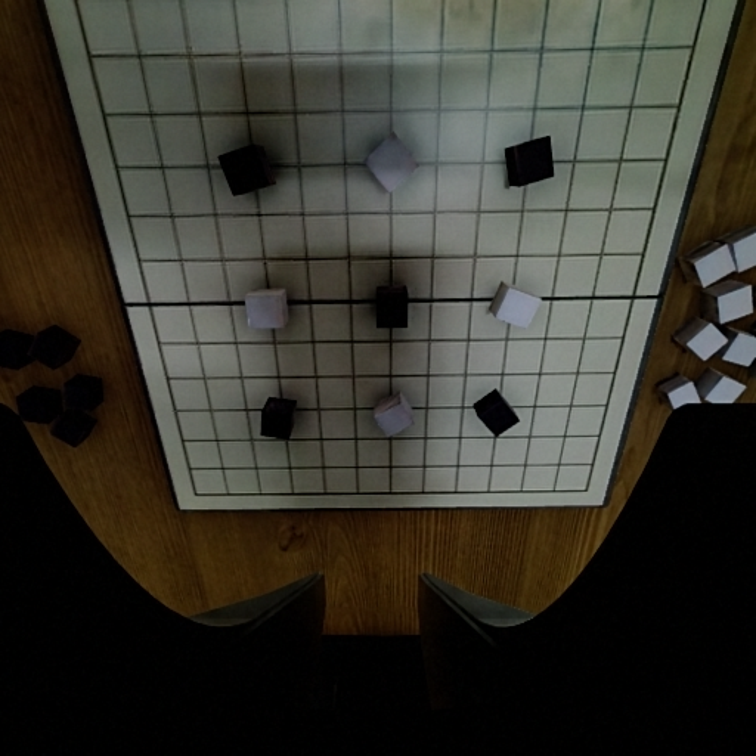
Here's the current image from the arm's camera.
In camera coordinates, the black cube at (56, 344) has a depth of 16.4 centimetres.
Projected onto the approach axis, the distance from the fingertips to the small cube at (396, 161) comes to 5.0 centimetres.
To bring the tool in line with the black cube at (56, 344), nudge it left.
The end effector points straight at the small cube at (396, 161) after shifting 0.7 centimetres to the right and 10.9 centimetres up.
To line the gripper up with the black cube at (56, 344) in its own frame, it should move 11.9 centimetres to the left and 4.8 centimetres up.
